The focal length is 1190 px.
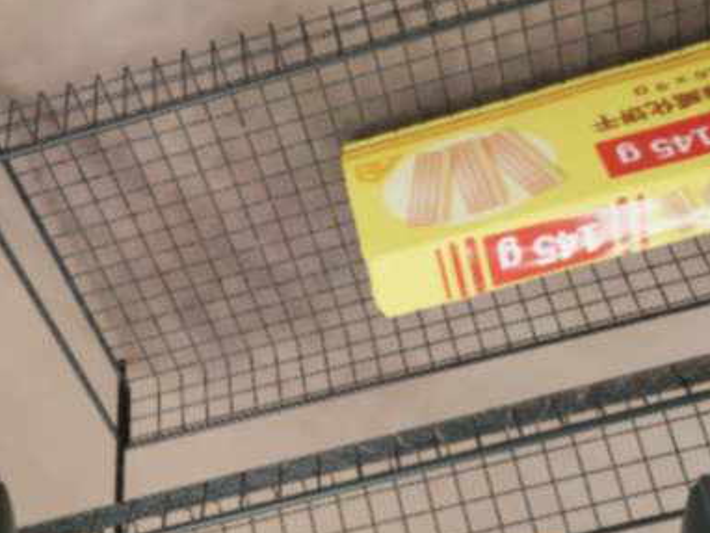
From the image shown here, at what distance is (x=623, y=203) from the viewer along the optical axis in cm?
46.4

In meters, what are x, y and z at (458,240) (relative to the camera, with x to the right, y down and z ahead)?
(0.040, -0.010, 0.468)

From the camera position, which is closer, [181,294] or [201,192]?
[201,192]

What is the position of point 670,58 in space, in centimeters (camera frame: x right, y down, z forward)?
(13.3, -8.8, 51.9)

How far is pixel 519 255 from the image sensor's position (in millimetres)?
476

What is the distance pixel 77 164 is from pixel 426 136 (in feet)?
0.50

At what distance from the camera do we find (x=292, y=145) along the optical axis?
20.71 inches

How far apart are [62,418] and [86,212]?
14.2 cm

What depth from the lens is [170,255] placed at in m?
0.58

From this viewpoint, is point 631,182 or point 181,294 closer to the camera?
point 631,182

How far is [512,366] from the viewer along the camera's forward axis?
658mm

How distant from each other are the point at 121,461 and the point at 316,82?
20.3 centimetres

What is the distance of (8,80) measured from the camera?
0.51m

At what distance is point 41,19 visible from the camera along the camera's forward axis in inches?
19.54

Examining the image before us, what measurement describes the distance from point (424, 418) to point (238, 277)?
15.0cm

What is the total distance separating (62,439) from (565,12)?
1.153ft

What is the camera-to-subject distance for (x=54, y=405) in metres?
0.64

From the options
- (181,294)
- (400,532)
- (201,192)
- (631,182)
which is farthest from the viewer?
(400,532)

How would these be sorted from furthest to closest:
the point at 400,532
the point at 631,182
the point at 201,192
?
the point at 400,532, the point at 201,192, the point at 631,182

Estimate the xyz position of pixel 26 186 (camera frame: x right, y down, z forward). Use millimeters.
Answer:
(-152, -37, 547)

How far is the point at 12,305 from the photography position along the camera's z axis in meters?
0.59

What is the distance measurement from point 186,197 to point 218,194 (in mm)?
15
